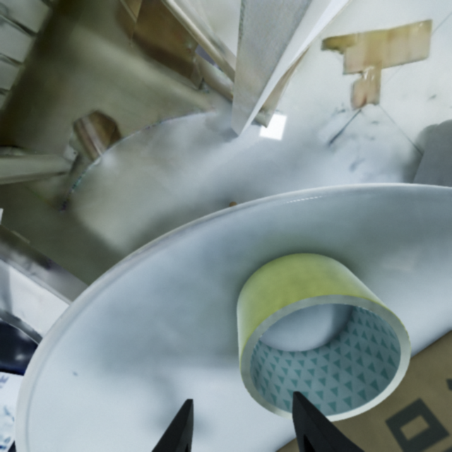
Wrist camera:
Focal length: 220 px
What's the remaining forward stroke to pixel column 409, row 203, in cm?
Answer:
4.2 cm
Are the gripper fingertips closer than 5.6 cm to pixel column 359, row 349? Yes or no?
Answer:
no
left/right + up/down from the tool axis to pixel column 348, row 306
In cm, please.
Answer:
right 7.9 cm, then up 2.1 cm
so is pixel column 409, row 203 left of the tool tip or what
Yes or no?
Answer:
no
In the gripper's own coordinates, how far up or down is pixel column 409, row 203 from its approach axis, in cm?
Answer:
up 9.4 cm
